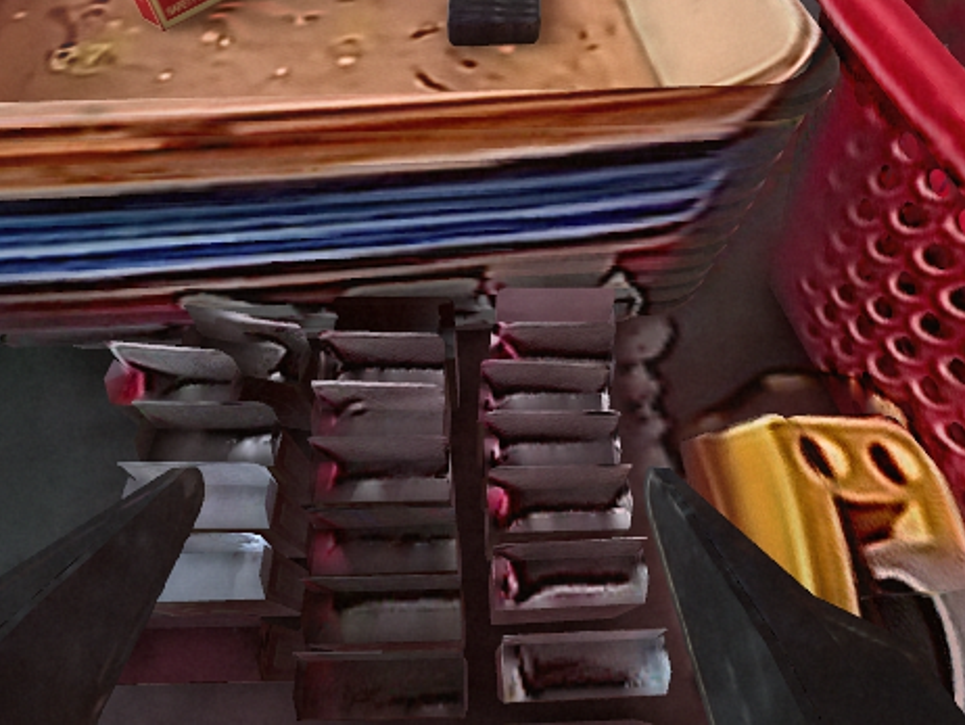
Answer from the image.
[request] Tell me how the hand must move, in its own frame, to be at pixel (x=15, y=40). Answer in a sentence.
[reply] It's 9 inches left, 3 inches up and 10 inches forward in the gripper's frame.
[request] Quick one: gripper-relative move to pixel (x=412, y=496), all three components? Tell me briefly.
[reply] 1 inch left, 5 inches down and 5 inches forward, gripper frame.
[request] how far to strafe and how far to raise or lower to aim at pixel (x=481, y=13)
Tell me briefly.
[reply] Adjust 0 inches right and 3 inches up.
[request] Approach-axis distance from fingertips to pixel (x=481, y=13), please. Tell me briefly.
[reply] Something like 10 inches.
